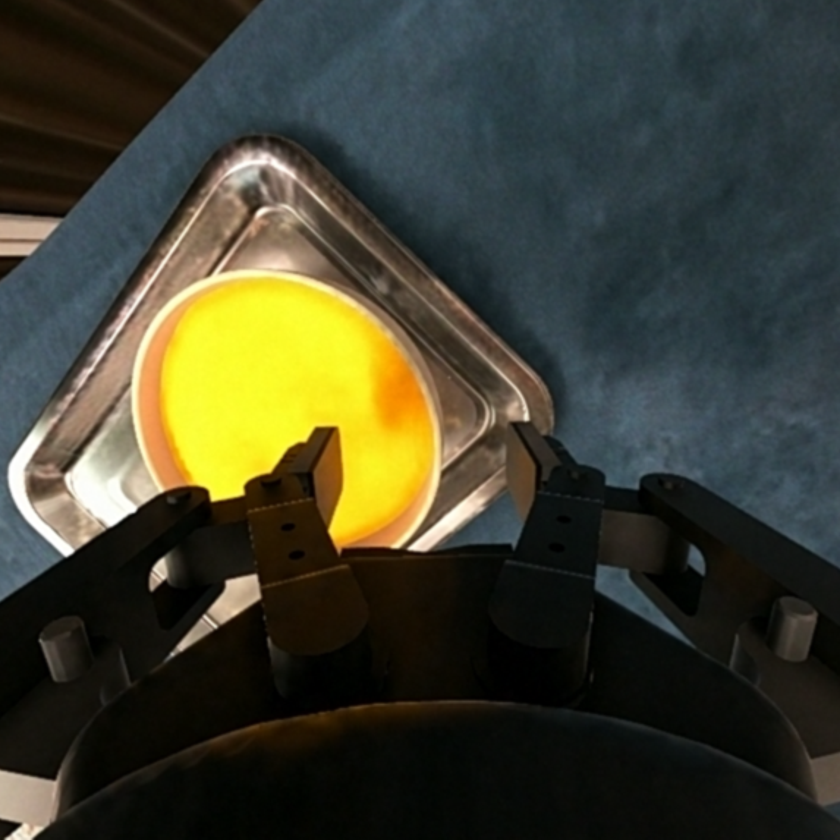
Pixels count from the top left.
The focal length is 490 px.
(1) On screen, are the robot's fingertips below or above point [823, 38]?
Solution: below
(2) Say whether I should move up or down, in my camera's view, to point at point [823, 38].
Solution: up
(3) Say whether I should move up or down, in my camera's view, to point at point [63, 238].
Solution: up
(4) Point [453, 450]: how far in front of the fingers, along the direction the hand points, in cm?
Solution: 6.4
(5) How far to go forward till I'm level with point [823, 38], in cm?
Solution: 4.1
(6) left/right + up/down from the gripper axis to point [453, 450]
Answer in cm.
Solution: right 1.4, down 2.5
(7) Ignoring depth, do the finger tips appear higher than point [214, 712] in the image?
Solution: yes
